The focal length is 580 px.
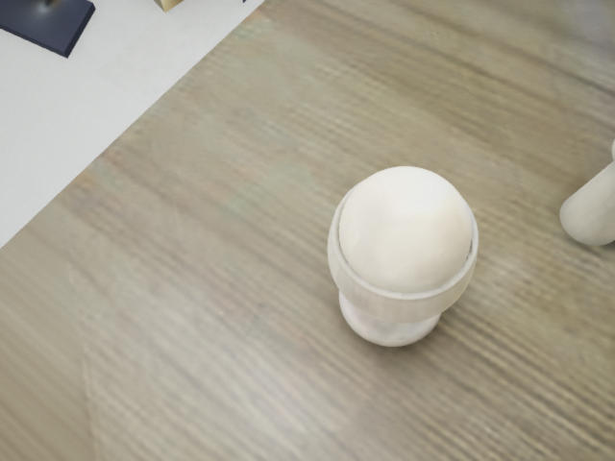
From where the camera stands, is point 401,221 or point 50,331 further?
point 50,331

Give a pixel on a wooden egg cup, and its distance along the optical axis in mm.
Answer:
(371, 321), 221 mm

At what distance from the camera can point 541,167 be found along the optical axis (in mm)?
257

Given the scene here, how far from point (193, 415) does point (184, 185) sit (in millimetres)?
102

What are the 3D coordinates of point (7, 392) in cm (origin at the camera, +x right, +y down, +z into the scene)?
(-11.6, 6.3, 22.3)

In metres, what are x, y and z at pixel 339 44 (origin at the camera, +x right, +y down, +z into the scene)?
(0.017, -0.096, 0.298)

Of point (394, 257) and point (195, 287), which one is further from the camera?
point (195, 287)

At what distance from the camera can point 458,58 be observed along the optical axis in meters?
0.290

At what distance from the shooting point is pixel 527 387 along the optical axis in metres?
0.213

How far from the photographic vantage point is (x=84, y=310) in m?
0.237

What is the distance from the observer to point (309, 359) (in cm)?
22.3

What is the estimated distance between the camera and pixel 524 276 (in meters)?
0.234

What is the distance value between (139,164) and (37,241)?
0.056 m

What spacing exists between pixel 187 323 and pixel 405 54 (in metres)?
0.171

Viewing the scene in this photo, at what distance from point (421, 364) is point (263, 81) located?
15.8cm

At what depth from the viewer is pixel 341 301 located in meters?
0.228

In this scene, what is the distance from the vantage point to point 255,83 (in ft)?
0.950

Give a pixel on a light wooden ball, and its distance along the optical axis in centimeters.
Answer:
[412, 247], 16.2 centimeters

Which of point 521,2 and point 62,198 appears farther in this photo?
point 521,2
